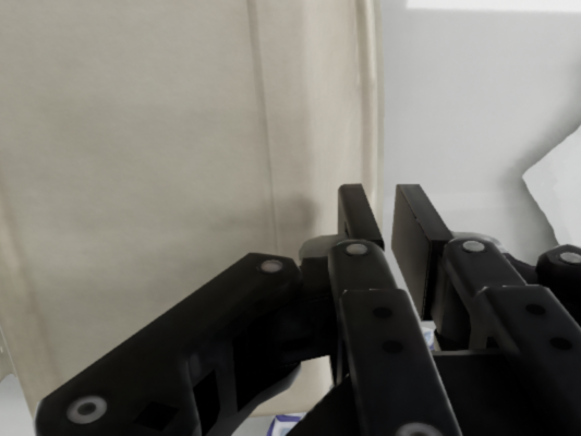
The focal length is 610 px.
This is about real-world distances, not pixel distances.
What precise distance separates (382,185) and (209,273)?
0.077 m

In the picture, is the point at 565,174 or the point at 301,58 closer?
the point at 301,58

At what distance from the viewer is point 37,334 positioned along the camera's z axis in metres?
0.198

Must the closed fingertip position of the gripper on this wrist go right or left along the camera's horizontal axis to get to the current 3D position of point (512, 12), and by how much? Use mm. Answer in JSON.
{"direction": "right", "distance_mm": 70}

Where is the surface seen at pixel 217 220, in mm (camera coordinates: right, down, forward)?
(-22, 1, 185)

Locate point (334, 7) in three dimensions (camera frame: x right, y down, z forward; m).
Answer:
(0.013, -0.063, 0.180)

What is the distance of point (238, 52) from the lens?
163 millimetres

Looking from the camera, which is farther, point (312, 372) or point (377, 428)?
point (312, 372)

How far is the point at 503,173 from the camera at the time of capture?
291 mm

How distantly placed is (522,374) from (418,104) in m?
0.195

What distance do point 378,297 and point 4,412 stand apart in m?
0.278

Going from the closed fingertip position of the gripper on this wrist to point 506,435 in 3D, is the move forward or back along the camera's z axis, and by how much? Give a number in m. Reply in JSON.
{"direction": "back", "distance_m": 0.090}

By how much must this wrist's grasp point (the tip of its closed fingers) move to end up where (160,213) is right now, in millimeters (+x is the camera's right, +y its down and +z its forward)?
(-64, -1, 9)

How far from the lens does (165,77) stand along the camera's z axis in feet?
0.539

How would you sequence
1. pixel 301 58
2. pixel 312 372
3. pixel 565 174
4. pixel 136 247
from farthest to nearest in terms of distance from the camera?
pixel 565 174, pixel 312 372, pixel 136 247, pixel 301 58

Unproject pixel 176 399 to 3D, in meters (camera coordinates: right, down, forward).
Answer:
(-0.016, 0.026, 0.087)

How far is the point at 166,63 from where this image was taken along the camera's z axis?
0.534 feet

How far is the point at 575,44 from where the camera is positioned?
0.878 feet

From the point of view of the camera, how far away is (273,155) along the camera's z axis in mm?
175

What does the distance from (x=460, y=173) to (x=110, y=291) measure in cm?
17.3

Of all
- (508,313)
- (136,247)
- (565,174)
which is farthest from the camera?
(565,174)

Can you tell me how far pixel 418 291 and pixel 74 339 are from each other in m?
0.118

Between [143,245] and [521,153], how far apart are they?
189 mm

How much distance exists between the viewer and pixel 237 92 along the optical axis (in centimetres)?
16.8

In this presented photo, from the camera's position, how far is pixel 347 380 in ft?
0.313

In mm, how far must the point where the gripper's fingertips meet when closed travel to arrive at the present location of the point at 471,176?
132

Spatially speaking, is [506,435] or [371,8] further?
[371,8]
